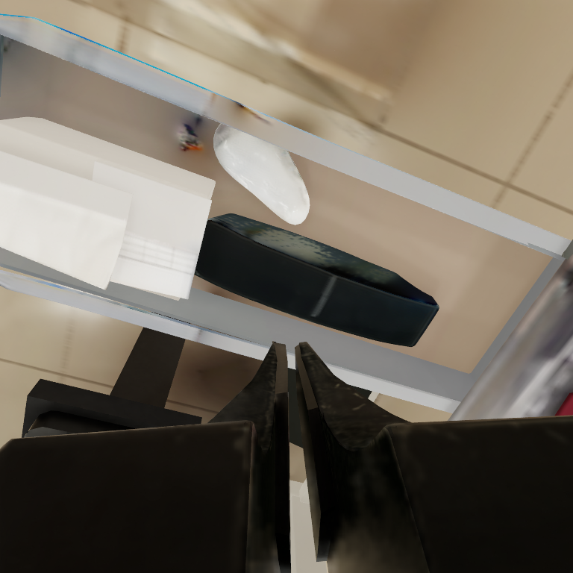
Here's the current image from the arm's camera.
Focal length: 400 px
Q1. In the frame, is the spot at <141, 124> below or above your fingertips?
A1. Above.

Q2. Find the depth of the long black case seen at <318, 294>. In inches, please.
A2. 9.3 in.

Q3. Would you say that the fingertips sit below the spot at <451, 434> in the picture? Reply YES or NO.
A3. NO.

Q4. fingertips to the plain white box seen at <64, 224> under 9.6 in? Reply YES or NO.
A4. YES.

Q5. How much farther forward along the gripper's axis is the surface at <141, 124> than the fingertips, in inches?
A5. 5.0 in.

